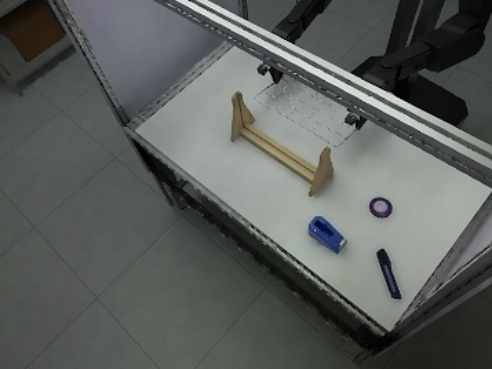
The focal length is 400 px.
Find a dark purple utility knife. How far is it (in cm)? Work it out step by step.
Location: (392, 285)
Endpoints: (380, 249), (397, 298)
Span in pixels = sqrt((397 - 380)**2 + (298 - 249)**2) = 52 px
Real span ~ 14.3 cm
Depth = focal length * real span / span in pixels = 400 * 14.3 / 52 = 110.0 cm
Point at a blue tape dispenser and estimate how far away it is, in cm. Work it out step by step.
Location: (323, 226)
Endpoints: (310, 221), (342, 248)
Span in pixels = sqrt((342 - 310)**2 + (248 - 221)**2) = 42 px
Real span ~ 12.0 cm
Depth = focal length * real span / span in pixels = 400 * 12.0 / 42 = 114.3 cm
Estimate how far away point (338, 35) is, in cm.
271.2
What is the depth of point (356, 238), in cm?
121.0
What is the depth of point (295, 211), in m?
1.279
